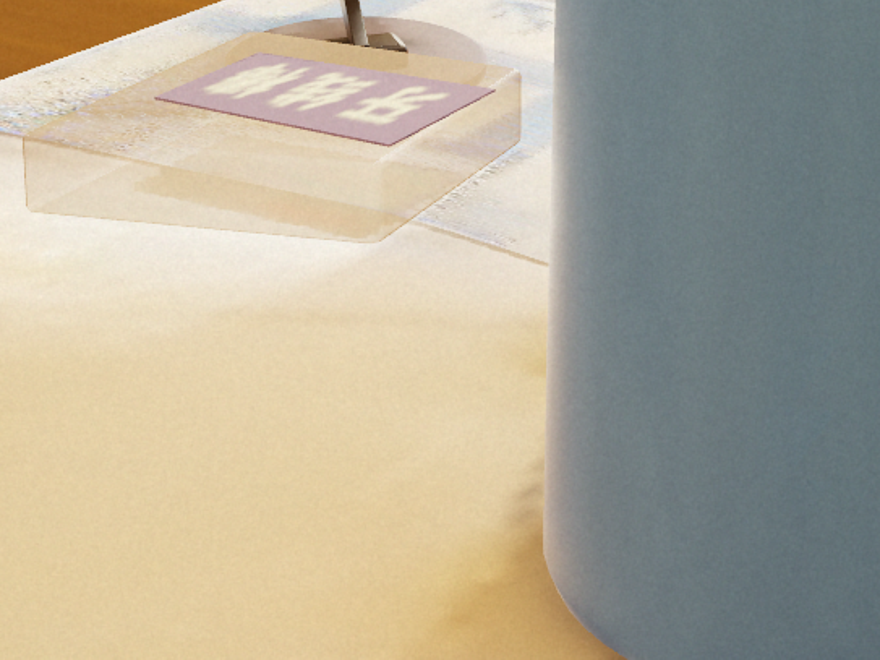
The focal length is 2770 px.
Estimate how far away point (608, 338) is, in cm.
53.9
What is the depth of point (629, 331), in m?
0.534
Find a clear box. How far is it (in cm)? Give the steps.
Position in the image: (242, 112)
Edges: (68, 115), (501, 155)
Span in the image = √((501 − 68)² + (155 − 115)²) = 435 px
True span ≈ 12.9 cm
Distance = focal length × true span / span in the image = 2770 × 12.9 / 435 = 82.1 cm
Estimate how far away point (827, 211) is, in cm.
50.3
